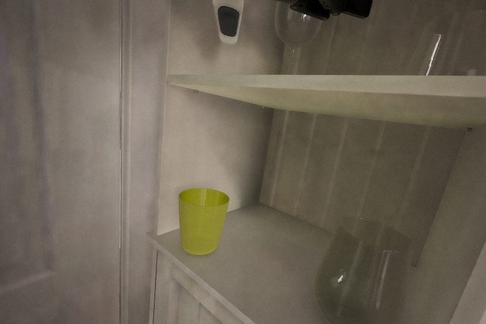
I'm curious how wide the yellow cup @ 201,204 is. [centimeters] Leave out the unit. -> 6.5
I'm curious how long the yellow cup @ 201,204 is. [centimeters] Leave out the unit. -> 10.4
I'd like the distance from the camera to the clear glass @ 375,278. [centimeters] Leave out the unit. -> 20.4
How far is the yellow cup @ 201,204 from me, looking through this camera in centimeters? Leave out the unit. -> 37.5
